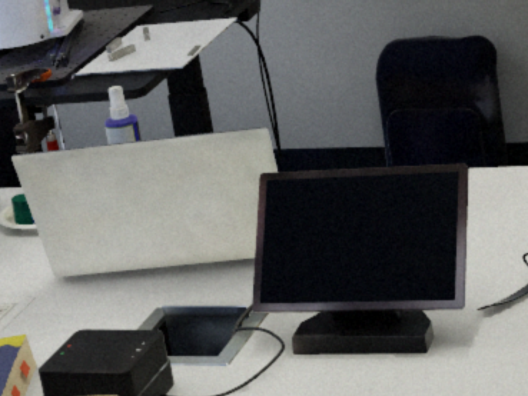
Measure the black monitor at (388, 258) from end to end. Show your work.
True size ≈ 25.7 cm
Endpoints: (255, 258), (466, 258)
Size in pixels = 466 - 255 = 211 px
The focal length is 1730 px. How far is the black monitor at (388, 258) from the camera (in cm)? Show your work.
Depth = focal length · true size / size in pixels = 1730 · 25.7 / 211 = 210.7 cm
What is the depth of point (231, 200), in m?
2.297
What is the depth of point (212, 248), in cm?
235.9
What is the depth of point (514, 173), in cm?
252.8
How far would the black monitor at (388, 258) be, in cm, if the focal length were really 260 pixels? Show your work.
Depth = focal length · true size / size in pixels = 260 · 25.7 / 211 = 31.7 cm
